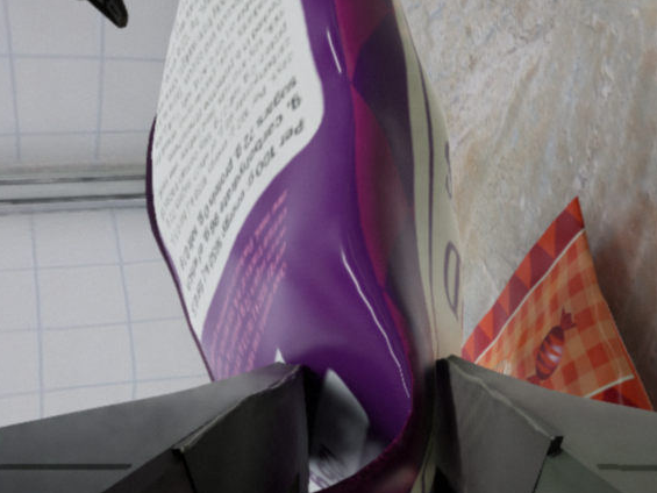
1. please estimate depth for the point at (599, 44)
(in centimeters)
About 26.8cm.
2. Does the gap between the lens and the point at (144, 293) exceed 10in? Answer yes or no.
Yes.
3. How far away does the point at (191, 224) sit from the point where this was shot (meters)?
About 0.124m.
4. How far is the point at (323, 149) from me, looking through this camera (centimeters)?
About 8.9cm.
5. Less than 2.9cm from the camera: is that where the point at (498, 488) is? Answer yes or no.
No.
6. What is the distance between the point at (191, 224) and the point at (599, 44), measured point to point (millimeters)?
About 191mm.
